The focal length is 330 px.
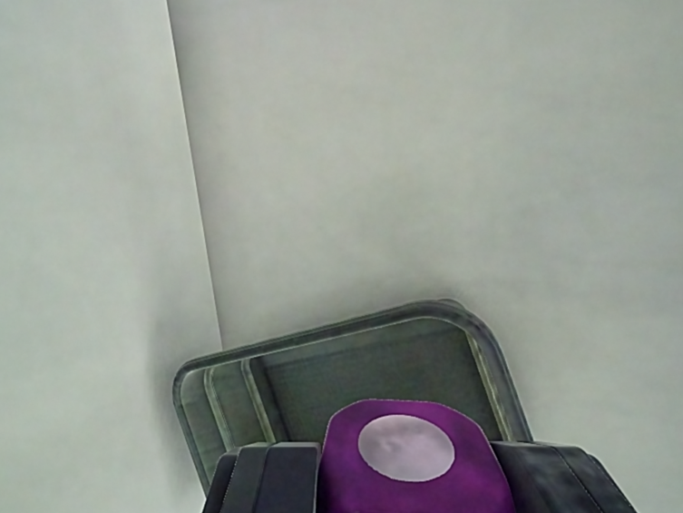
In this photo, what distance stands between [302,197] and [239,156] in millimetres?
55

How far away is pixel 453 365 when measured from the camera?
17.6 cm

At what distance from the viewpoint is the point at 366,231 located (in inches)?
7.37

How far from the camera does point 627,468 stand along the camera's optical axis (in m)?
0.15

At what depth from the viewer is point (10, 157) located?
141 millimetres

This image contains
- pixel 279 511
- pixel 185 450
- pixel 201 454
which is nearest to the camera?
pixel 279 511

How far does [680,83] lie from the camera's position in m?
0.13

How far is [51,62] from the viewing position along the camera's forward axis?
157 mm

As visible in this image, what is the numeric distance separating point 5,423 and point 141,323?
0.07 m

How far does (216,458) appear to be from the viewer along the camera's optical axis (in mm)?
188

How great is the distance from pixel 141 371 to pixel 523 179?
22.7cm

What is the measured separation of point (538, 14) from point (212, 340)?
261mm

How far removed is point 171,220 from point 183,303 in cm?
5.5

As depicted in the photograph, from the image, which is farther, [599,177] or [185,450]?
[185,450]

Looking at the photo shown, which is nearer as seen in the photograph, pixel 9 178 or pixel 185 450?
pixel 9 178

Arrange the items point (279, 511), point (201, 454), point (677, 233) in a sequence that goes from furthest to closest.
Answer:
point (201, 454), point (677, 233), point (279, 511)

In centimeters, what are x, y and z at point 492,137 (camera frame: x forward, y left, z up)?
(15.6, -7.2, 5.7)

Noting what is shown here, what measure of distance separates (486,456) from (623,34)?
0.17m

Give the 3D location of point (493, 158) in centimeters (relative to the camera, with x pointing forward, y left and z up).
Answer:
(15.7, -7.3, 4.7)

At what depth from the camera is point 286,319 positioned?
218 millimetres

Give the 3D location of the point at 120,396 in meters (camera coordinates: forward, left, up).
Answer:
(0.176, 0.119, -0.075)

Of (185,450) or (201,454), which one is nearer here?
(201,454)

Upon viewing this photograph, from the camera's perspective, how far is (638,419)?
0.488 ft
